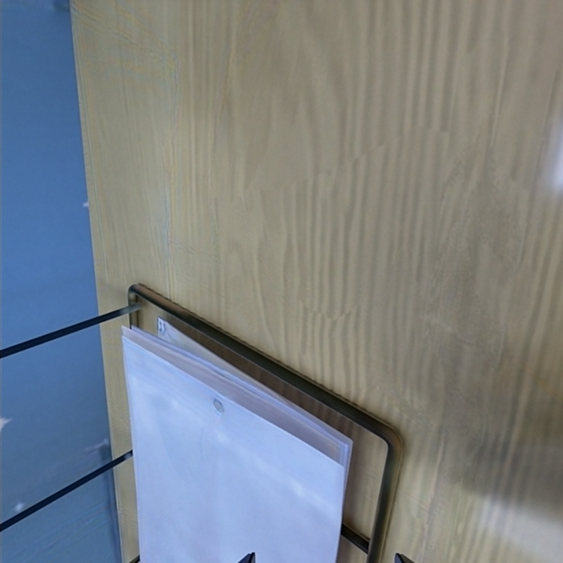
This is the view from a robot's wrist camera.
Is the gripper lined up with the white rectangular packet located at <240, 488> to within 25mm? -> nope
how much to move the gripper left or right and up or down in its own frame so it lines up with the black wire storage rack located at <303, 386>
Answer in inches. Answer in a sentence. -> Aligning the claw with the black wire storage rack located at <303, 386> in the gripper frame takes 0.3in to the left and 1.9in up.
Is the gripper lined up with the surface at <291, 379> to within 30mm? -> nope
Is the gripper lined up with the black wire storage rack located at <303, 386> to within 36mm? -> nope
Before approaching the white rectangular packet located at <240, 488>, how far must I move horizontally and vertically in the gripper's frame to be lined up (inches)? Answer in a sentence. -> The alignment correction needed for the white rectangular packet located at <240, 488> in the gripper frame is 1.7in to the left and 0.5in down.
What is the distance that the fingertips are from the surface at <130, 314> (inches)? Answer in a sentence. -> Measured at the fingertips, my distance to the surface at <130, 314> is 9.1in.
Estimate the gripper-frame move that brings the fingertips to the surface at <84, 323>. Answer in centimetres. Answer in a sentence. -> The fingertips will meet the surface at <84, 323> after a gripper-frame move of 14.2cm to the left, 7.5cm up and 14.1cm forward.
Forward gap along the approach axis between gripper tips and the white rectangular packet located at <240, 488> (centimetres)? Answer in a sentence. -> In the pointing direction, the distance still to close between the jaws and the white rectangular packet located at <240, 488> is 10.3cm.
